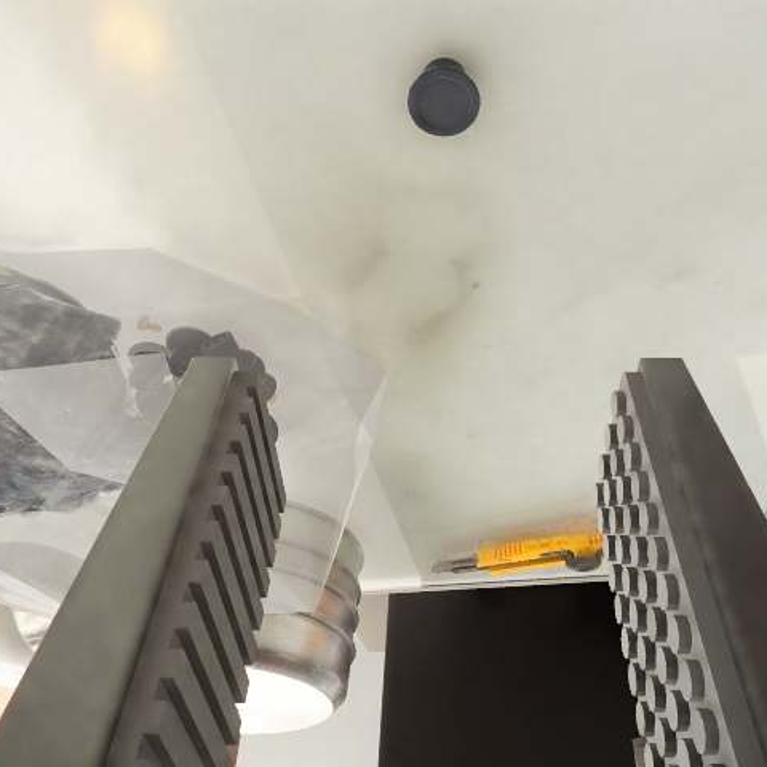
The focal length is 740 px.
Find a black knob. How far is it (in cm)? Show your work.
Pixel: (440, 114)
Endpoints: (421, 72), (464, 129)
Size in pixels = √((464 − 421)² + (129 − 72)²) = 71 px
Actual size ≈ 2.4 cm
Distance from the camera = focal length × actual size ÷ size in pixels = 740 × 2.4 ÷ 71 = 25.0 cm
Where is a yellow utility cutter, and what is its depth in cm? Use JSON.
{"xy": [580, 542], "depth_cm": 48.0}
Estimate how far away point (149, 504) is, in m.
0.067
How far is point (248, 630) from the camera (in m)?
0.078
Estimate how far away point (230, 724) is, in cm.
7.1
